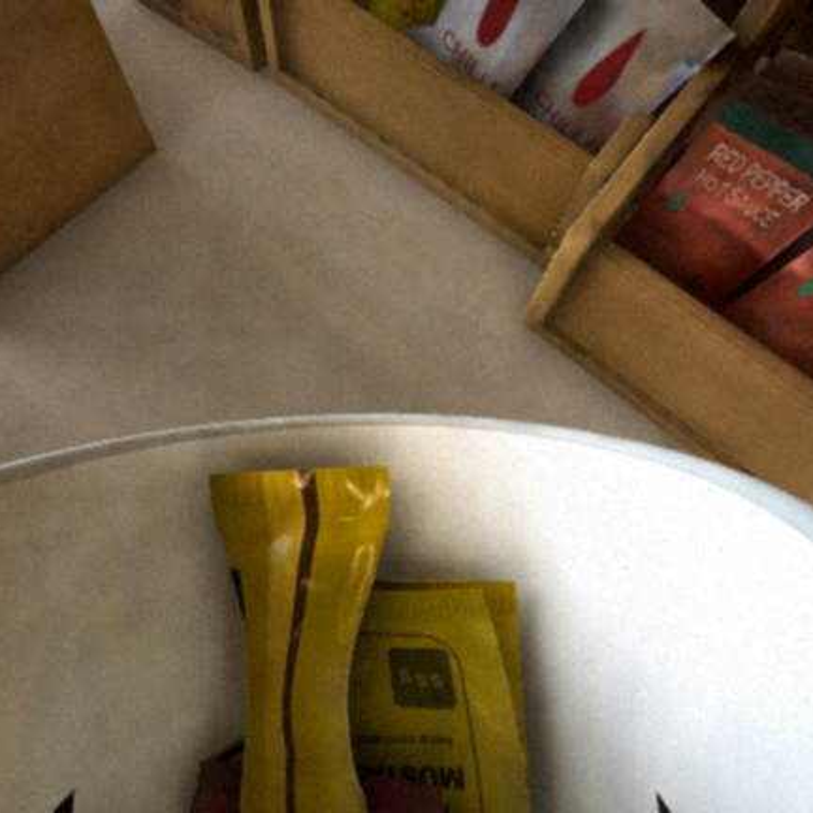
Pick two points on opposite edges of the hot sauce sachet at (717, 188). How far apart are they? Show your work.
Physical size ≈ 3.7 cm
Endpoints: (681, 157), (785, 246)
Size in the image = √((785 − 681)² + (246 − 157)²) = 137 px
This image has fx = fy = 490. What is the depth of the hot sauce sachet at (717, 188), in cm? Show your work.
Distance from the camera = focal length × physical size / size in the image = 490 × 3.7 / 137 = 13.2 cm
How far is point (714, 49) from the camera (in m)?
0.134
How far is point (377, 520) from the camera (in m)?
0.070
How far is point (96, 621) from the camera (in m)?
0.063
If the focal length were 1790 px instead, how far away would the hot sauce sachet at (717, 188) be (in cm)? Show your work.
Distance from the camera = focal length × physical size / size in the image = 1790 × 3.7 / 137 = 48.3 cm
